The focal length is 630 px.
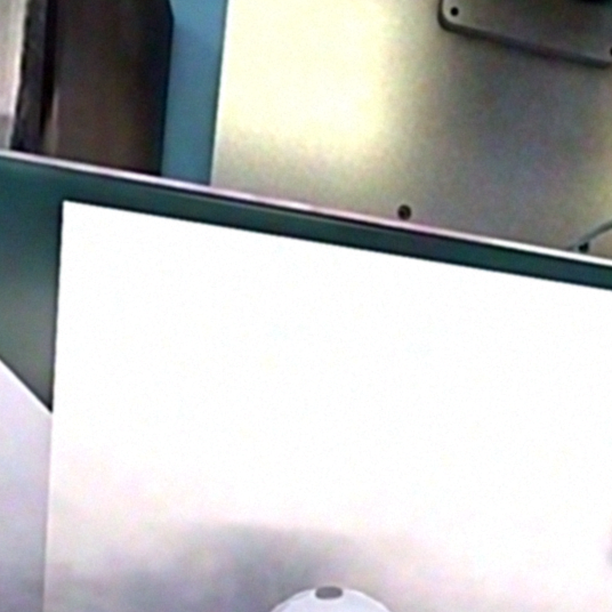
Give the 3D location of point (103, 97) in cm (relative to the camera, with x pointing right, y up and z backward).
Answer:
(-16.3, 16.1, -58.6)

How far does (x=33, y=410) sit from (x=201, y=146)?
0.80 meters

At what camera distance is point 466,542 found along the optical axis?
0.604 ft

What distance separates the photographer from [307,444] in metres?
0.18

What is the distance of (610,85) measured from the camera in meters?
0.61

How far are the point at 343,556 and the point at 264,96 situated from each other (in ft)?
1.55

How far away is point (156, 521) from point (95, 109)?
0.46 meters

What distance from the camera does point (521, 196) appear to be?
0.60 meters

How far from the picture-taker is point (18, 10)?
19.35 inches

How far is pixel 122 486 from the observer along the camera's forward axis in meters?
0.18

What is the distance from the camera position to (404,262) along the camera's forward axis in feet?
0.61

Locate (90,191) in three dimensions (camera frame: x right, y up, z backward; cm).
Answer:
(-5.5, 2.7, -18.2)

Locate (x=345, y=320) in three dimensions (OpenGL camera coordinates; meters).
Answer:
(0.012, -0.006, -0.184)

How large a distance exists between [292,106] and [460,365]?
43.9cm

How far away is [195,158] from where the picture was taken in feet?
3.07

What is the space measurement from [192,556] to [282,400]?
0.175 ft

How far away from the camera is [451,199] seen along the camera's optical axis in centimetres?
59.3
